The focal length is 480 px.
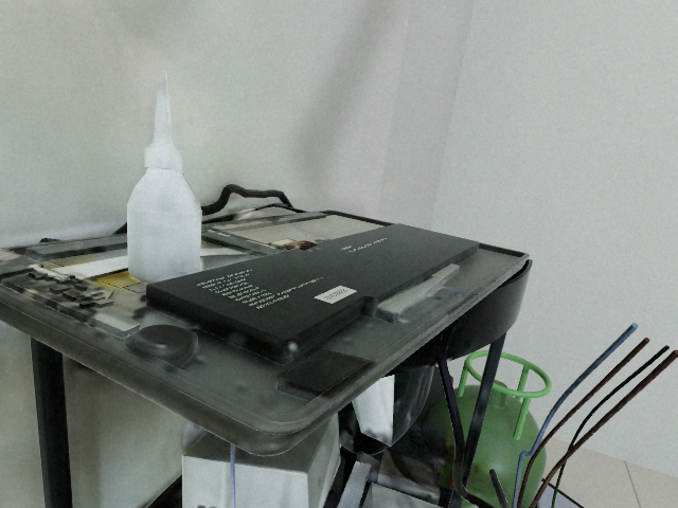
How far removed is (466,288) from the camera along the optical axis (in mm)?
288

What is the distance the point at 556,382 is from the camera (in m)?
1.608

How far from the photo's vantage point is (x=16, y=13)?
0.245 metres

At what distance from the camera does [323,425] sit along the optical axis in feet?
1.699

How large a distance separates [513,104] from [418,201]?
46.1 centimetres

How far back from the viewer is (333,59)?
2.009ft

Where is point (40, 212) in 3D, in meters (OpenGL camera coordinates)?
(-0.178, 0.025, -0.284)

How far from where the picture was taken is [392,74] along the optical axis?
2.817ft

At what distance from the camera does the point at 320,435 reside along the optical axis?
1.626 ft

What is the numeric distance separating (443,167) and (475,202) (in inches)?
6.17

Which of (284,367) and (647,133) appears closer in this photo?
(284,367)

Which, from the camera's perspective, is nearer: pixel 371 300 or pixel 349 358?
pixel 349 358

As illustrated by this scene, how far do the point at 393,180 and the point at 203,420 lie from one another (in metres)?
0.936

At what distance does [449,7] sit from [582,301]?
97.9cm

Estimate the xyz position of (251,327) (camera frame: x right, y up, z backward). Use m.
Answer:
(-0.031, -0.026, -0.170)

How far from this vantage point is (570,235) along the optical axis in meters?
1.496

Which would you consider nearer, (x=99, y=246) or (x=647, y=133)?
(x=99, y=246)
